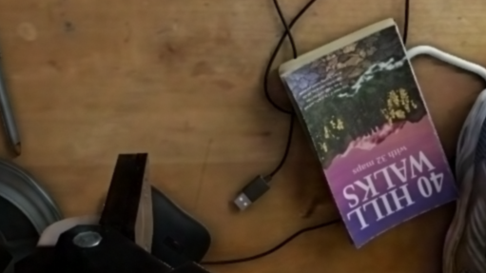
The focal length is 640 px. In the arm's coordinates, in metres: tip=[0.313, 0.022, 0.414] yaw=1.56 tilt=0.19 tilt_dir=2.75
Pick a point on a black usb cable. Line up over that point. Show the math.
Black usb cable: at (243, 203)
Where the gripper would land: (196, 51)
Offset right in the image ≈ 0.037 m
Offset up in the image ≈ -0.137 m
Image right, in the arm's axes = (cos(yaw), sin(yaw)) = (cos(1.56), sin(1.56)) = (0.011, 1.000)
Image up, in the arm's axes = (-sin(yaw), cos(yaw)) = (-1.000, 0.011)
Move = offset right × image right + offset up × image up = 0.037 × (0.011, 1.000) + (-0.137) × (-1.000, 0.011) = (0.137, 0.035) m
Goal = tip + move = (0.313, 0.022) + (0.137, 0.035) = (0.450, 0.057) m
Length of the move = √(0.137² + 0.035²) = 0.141 m
Lined up already (within 0.02 m)? 0.141 ≥ 0.02, so no
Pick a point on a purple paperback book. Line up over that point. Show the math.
Purple paperback book: at (384, 126)
Where the gripper would land: (196, 51)
Offset right in the image ≈ 0.160 m
Offset up in the image ≈ -0.067 m
Image right, in the arm's axes = (cos(yaw), sin(yaw)) = (cos(1.56), sin(1.56)) = (0.011, 1.000)
Image up, in the arm's axes = (-sin(yaw), cos(yaw)) = (-1.000, 0.011)
Move = offset right × image right + offset up × image up = 0.160 × (0.011, 1.000) + (-0.067) × (-1.000, 0.011) = (0.069, 0.159) m
Goal = tip + move = (0.313, 0.022) + (0.069, 0.159) = (0.382, 0.181) m
Length of the move = √(0.069² + 0.159²) = 0.173 m
Lined up already (within 0.02 m)? 0.173 ≥ 0.02, so no
